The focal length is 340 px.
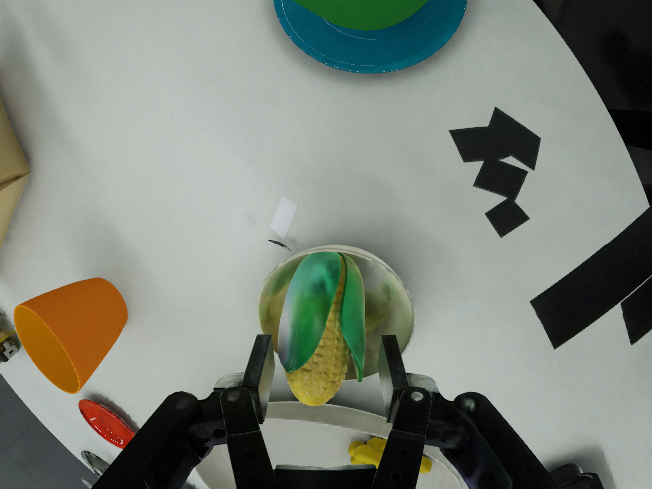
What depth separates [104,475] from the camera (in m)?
0.068

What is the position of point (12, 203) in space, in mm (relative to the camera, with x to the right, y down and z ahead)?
(-303, -40, 225)

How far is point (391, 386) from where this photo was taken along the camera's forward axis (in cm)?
12.1

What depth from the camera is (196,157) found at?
0.615 feet

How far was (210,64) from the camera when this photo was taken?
16.6 cm

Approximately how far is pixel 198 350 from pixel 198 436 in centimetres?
15.1

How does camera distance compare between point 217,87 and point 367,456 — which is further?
point 367,456

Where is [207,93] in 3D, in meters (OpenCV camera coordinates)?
(-0.068, -0.087, 0.172)

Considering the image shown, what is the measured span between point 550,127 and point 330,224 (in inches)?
5.29

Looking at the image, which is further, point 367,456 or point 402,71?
point 367,456

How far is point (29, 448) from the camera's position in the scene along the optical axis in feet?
1.739

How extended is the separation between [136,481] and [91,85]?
24.2 cm

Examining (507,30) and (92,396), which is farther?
(92,396)

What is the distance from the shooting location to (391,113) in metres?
0.160

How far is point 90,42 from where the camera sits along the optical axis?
170 millimetres

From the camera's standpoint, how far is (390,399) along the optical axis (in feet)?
0.399

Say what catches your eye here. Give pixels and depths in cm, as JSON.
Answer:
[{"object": "toy corn", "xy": [308, 310], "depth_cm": 14.6}, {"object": "orange cup", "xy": [78, 320], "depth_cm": 18.5}, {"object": "small red plate", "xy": [118, 435], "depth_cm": 34.2}]

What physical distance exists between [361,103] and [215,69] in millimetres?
86
